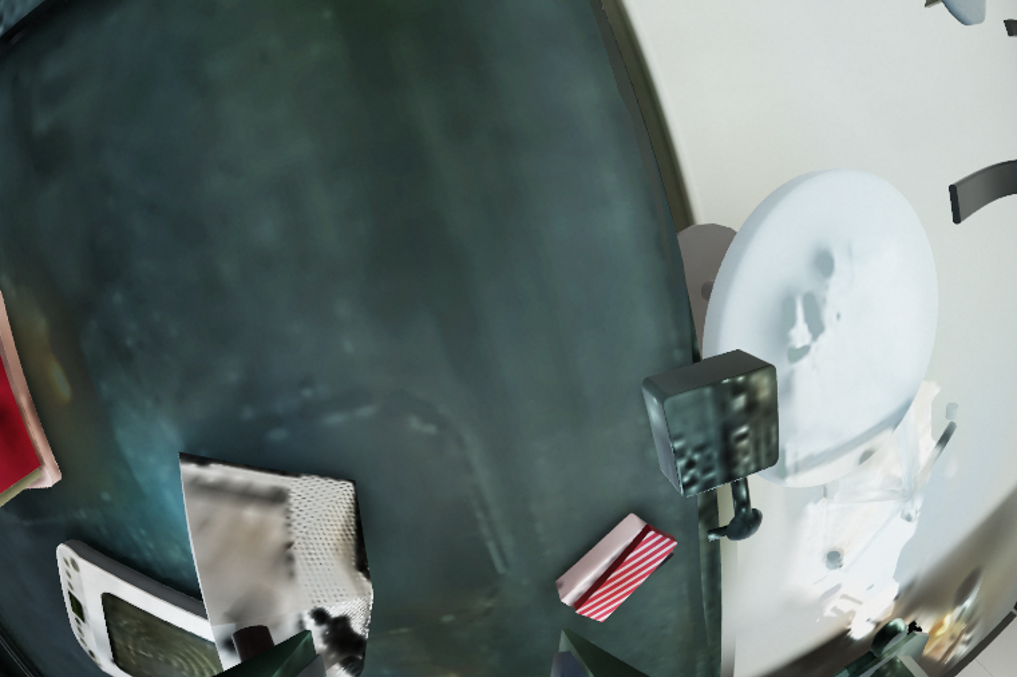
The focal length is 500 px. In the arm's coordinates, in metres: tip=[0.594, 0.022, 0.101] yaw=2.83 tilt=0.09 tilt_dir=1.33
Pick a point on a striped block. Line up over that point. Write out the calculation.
Striped block: pixel (606, 579)
Where the gripper would land: (446, 396)
Gap right in the picture ≈ 0.095 m
Gap up in the picture ≈ -0.112 m
Picture right, in the arm's axes = (cos(yaw), sin(yaw)) = (cos(2.83), sin(2.83)) = (-0.952, 0.307)
Picture up, in the arm's axes = (-sin(yaw), cos(yaw)) = (-0.307, -0.952)
Move = gap right · picture right + gap up · picture up = 0.095 · (-0.952, 0.307) + (-0.112) · (-0.307, -0.952) = (-0.056, 0.136) m
New position = tip + move = (0.594, 0.022) + (-0.056, 0.136) = (0.538, 0.158) m
Distance to move = √((-0.056)² + 0.136²) = 0.147 m
Lined up before the move (within 0.02 m)? 0.147 ≥ 0.02, so no
